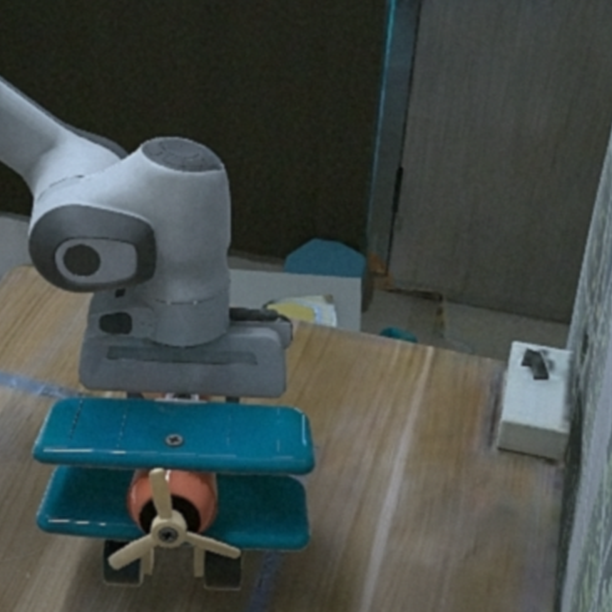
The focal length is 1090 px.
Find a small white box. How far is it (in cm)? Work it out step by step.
Position in the image: (544, 405)
Endpoints: (503, 395), (571, 405)
Apparent size = √((571 - 503)² + (405 - 395)²) = 69 px
True size ≈ 7.3 cm
Distance = focal length · true size / apparent size = 1090 · 7.3 / 69 = 115.3 cm
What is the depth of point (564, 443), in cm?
118.4
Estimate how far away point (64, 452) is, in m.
0.95
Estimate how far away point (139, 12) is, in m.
2.58
